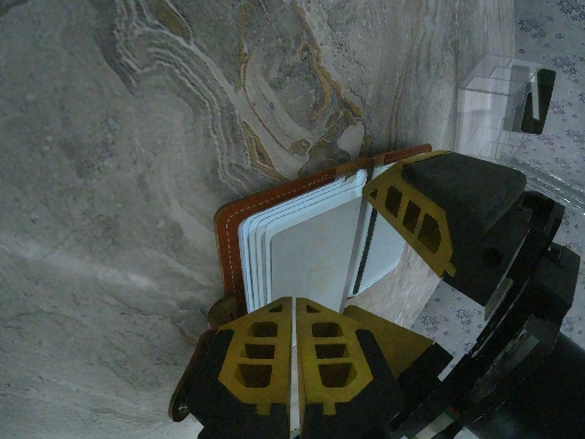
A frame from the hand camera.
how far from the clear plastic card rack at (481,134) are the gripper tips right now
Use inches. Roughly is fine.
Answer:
approx. 9 inches
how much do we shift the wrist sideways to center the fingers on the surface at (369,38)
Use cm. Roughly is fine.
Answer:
right by 3 centimeters
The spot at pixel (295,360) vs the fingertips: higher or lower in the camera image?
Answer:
lower
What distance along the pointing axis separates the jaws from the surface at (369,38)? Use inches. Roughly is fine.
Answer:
approx. 2 inches
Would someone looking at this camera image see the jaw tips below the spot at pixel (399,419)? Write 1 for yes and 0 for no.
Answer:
0
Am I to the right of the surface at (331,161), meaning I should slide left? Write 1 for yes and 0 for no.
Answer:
0
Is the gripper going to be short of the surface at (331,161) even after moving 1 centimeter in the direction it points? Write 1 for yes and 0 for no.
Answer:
1
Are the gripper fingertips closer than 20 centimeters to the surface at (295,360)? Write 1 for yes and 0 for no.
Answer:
1
